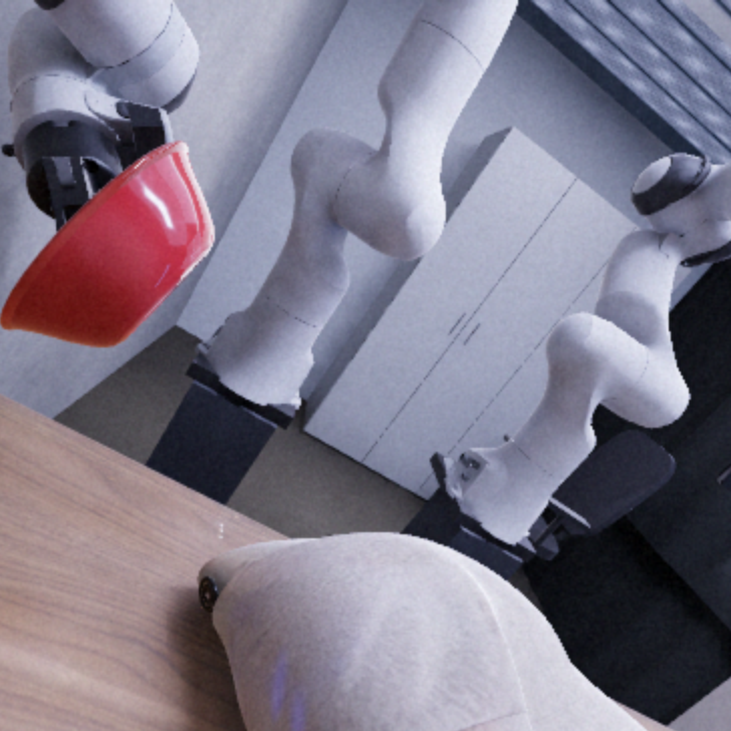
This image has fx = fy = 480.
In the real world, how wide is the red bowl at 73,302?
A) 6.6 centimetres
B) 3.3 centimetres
A

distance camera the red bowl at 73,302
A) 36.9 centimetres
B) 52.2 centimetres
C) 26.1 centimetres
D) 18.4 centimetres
C

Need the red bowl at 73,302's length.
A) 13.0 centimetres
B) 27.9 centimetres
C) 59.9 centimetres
A

